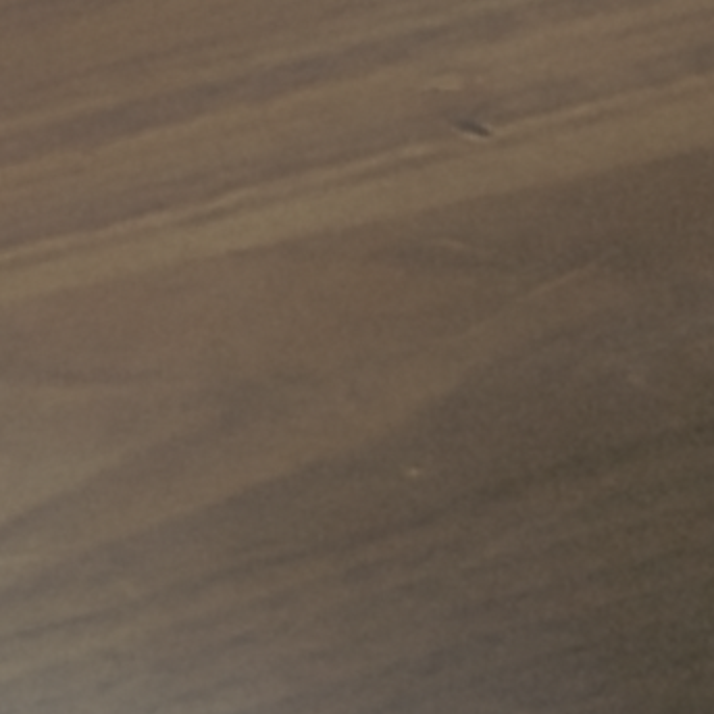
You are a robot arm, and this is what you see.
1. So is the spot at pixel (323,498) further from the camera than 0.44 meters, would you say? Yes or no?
No.
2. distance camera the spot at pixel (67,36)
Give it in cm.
About 23.0 centimeters.
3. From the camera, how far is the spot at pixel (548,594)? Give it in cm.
It's about 21.5 centimeters away.
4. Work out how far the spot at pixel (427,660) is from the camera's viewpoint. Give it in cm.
21.3 centimeters or so.
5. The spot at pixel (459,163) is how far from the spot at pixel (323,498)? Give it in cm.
5.2 centimeters or so.
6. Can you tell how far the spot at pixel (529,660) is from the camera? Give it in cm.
It's roughly 21.3 centimeters from the lens.
